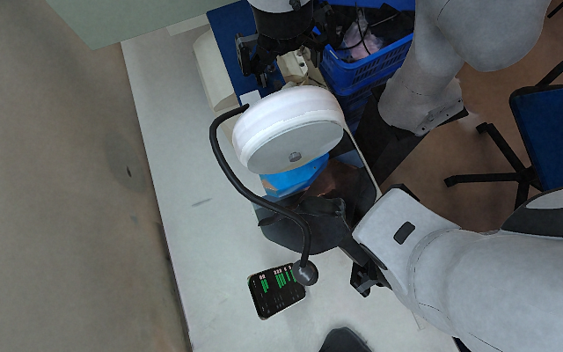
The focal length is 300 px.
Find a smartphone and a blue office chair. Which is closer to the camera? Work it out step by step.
Smartphone: at (269, 298), depth ~ 55.0 cm
Blue office chair: at (539, 119), depth ~ 98.5 cm
Compare the depths: 55.0 < 98.5
Closer to the camera: smartphone
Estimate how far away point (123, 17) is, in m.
0.53
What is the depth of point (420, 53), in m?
0.59
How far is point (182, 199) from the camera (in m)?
0.77
